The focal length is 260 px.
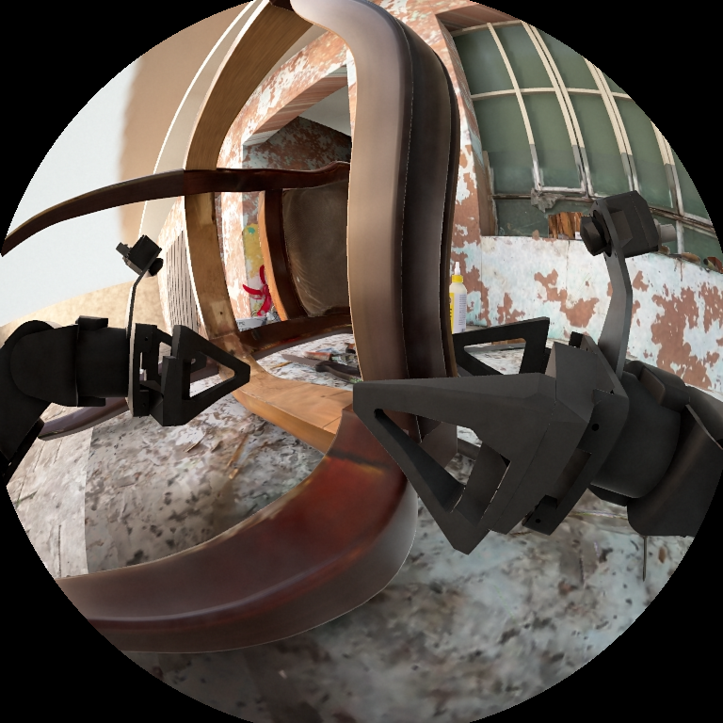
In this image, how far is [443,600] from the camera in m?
0.111

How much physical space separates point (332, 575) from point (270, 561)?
0.026m

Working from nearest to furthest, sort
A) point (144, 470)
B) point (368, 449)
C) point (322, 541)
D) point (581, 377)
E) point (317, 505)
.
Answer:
point (581, 377), point (322, 541), point (317, 505), point (368, 449), point (144, 470)

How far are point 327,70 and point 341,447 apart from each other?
1827 millimetres

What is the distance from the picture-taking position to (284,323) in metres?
0.527

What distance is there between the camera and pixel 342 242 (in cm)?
64.6

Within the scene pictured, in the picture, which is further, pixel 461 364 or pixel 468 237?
pixel 468 237

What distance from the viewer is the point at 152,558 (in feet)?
0.392

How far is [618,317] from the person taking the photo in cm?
6.7

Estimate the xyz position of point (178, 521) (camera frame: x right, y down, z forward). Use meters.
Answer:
(-0.169, 0.147, 0.165)

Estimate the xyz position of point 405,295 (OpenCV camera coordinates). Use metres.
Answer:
(0.020, -0.030, 0.112)

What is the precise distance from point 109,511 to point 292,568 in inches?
10.38

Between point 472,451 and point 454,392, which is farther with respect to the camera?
point 472,451

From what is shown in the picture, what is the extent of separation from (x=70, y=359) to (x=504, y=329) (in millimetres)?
294

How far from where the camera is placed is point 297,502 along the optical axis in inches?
4.41

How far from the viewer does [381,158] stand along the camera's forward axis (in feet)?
0.271

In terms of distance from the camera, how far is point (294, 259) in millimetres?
575

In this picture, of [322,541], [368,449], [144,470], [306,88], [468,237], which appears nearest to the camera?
[322,541]

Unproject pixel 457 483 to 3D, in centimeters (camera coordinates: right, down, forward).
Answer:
(3.7, 4.7, 8.8)

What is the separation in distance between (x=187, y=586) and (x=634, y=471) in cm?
18.8

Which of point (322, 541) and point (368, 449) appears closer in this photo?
point (322, 541)

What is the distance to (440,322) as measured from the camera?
5.53 inches

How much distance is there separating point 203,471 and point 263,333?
0.998ft
